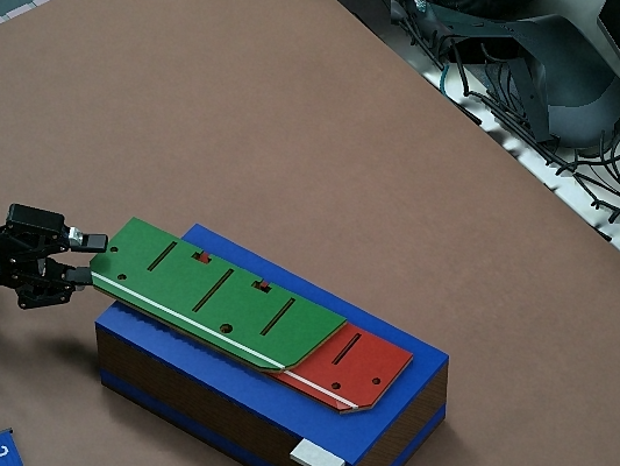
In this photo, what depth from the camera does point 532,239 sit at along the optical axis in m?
2.62

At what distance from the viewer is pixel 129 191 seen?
267.6 centimetres

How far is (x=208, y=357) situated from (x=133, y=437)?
5.33 inches

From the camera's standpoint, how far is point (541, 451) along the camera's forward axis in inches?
94.68

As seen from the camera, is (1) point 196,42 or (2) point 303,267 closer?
(2) point 303,267

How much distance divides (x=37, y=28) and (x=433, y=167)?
551 millimetres

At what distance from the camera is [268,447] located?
7.675 feet

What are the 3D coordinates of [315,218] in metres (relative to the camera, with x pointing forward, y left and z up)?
(2.644, -0.007, 0.017)

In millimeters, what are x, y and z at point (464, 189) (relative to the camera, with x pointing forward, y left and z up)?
(2677, -182, 51)

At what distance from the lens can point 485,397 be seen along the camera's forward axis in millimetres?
2456

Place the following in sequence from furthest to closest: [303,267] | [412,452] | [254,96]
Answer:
[254,96], [303,267], [412,452]

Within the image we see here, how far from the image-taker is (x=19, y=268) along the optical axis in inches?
96.02

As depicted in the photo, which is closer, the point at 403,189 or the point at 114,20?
the point at 403,189

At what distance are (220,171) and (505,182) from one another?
1.105 feet

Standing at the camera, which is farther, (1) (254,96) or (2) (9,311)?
(1) (254,96)

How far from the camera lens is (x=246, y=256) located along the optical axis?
245.9cm

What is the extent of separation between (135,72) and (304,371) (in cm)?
62.8

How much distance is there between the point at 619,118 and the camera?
2740 millimetres

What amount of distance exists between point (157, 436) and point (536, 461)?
0.40 m

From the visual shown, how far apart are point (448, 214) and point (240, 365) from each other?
40.8cm

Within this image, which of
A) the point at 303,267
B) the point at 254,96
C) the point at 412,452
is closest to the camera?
the point at 412,452

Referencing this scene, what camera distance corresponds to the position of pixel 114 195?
8.767 feet

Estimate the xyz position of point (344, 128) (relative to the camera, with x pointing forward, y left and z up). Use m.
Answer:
(2.749, -0.042, 0.126)
